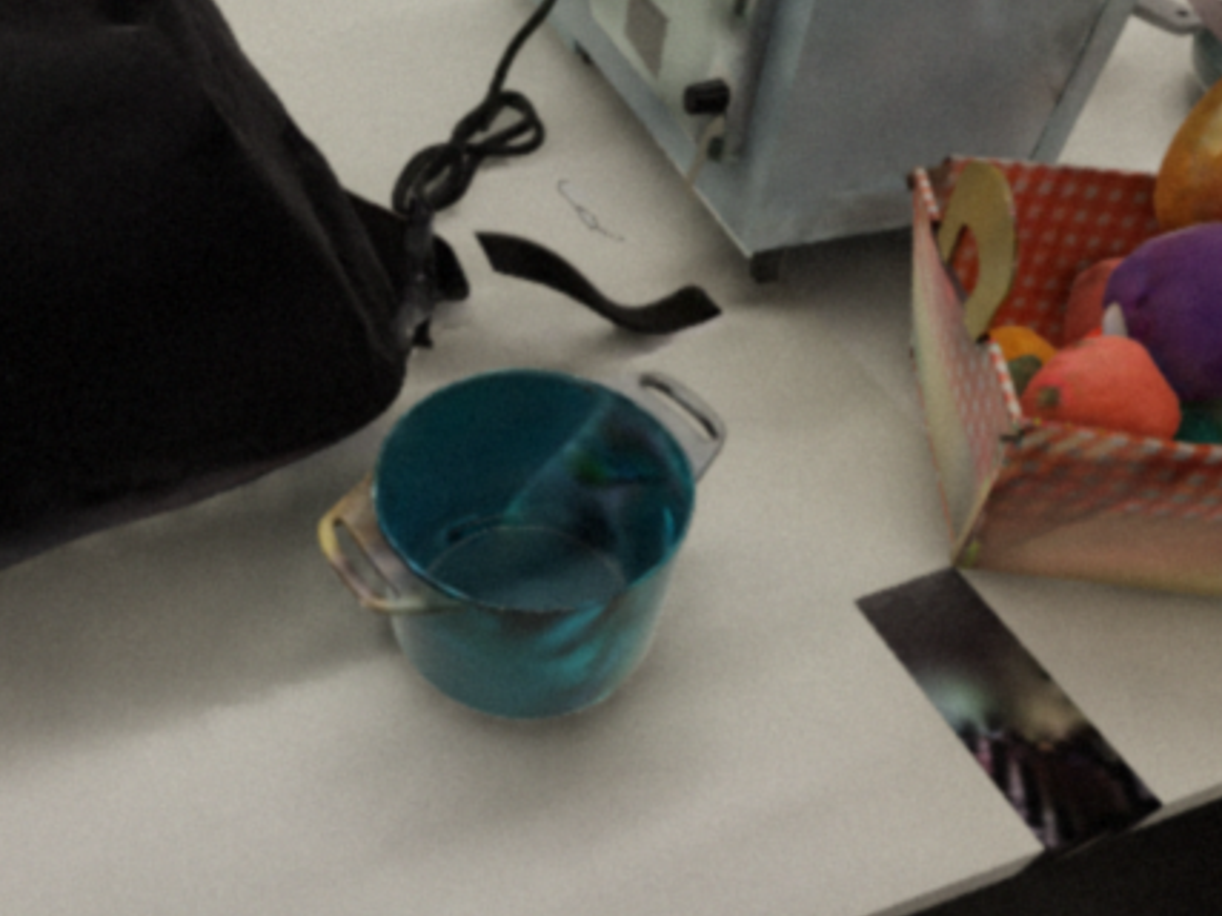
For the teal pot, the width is 4.7 inches.
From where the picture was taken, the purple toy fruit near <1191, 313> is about 13.5 inches away.
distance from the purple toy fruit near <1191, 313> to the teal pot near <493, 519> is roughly 10.7 inches
